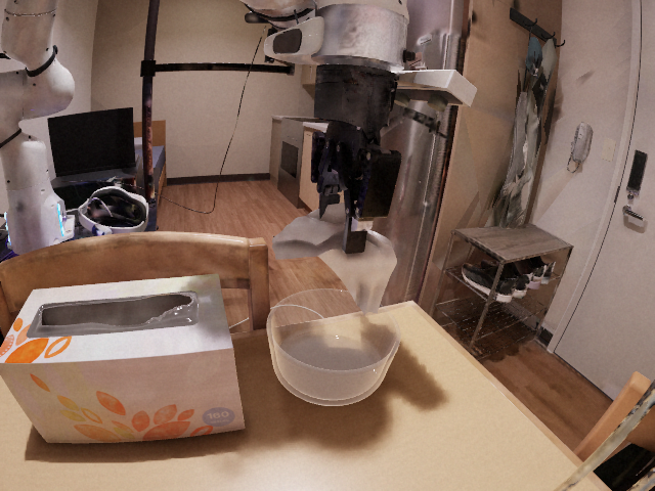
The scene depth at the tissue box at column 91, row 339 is 220 mm.
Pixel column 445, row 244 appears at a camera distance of 1456 mm.
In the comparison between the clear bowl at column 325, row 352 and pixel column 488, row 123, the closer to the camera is the clear bowl at column 325, row 352.
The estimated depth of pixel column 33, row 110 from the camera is 433 mm.
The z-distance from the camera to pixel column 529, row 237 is 1440 mm.
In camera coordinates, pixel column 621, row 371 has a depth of 1095 mm.
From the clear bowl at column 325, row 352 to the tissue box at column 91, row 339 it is 277 mm.
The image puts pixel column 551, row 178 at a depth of 1538 mm.
